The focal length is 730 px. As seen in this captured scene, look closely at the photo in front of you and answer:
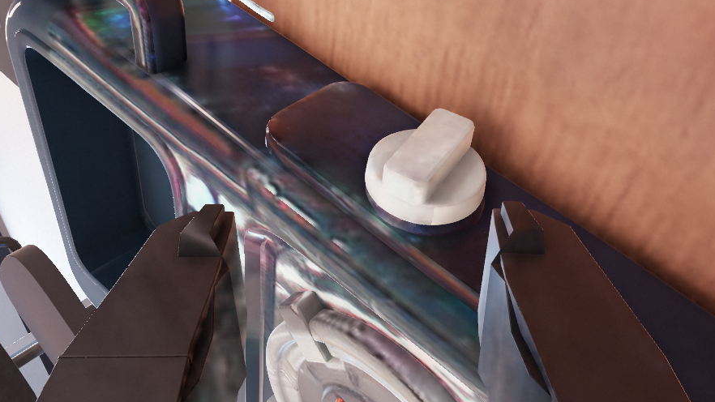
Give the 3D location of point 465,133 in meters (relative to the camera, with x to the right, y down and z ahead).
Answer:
(0.024, -0.015, 0.158)

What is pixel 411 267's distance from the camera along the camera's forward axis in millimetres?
154

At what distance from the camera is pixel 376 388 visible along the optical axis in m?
0.18

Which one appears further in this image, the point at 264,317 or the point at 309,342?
the point at 264,317

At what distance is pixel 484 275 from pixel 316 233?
2.28 inches

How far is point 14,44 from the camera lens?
0.762 ft

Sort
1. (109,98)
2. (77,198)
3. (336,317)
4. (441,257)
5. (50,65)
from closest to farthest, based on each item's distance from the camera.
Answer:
(441,257)
(336,317)
(109,98)
(50,65)
(77,198)

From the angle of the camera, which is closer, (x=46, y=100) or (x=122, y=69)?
(x=122, y=69)

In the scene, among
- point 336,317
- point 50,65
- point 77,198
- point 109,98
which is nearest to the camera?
point 336,317

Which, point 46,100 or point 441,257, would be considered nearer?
point 441,257

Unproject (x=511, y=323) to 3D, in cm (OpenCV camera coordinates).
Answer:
(1.9, 1.5, 8.8)

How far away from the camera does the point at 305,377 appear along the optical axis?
20.2 centimetres

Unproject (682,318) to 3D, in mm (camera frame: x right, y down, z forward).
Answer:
(66, 24, 146)

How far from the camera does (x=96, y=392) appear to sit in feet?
0.26

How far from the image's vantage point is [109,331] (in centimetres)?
8.6

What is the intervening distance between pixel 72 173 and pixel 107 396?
210mm

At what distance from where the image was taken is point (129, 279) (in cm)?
9.4

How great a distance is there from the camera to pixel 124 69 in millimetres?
193

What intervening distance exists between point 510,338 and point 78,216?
0.23m

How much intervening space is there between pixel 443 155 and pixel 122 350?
0.09 m

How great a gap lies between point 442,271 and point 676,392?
0.07 meters

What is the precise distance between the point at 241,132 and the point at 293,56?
0.114 ft

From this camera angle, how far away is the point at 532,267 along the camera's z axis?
0.310 feet
